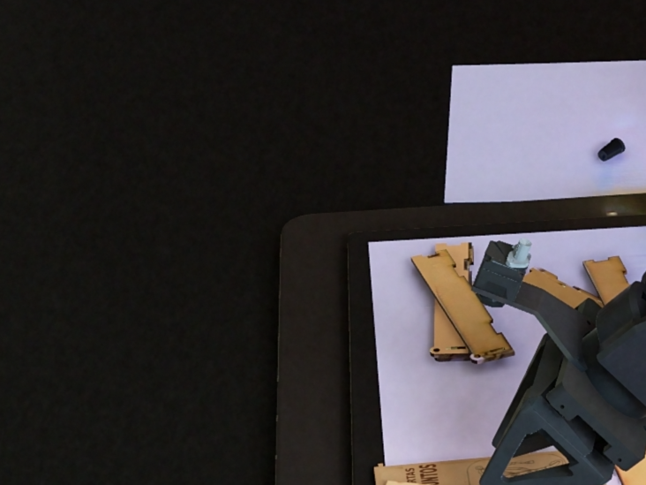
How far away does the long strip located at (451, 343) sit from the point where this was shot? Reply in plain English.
The camera is 5.4 feet from the long strip located at (451, 343).

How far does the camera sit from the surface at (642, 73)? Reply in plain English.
Depth: 6.6 feet.

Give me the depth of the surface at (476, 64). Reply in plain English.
Roughly 6.7 feet.

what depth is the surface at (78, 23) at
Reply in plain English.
Looks like 7.1 feet.

